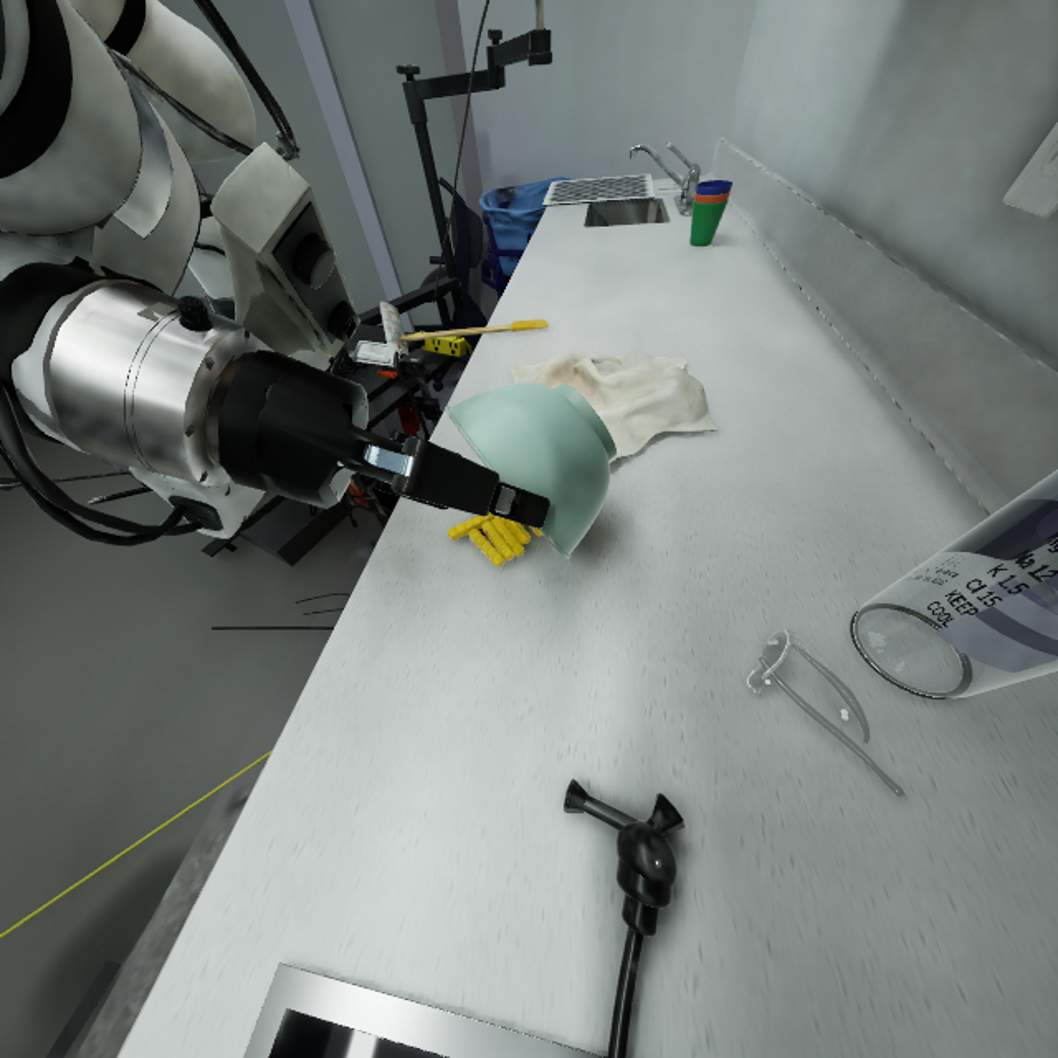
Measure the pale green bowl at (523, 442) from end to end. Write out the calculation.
Real size ≈ 12.2 cm
Edge pixels: (498, 387), (599, 509)
Size in pixels = √((599 − 498)² + (509 − 387)²) = 158 px
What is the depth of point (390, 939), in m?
0.203
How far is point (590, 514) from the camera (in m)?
0.281
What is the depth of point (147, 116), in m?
0.158
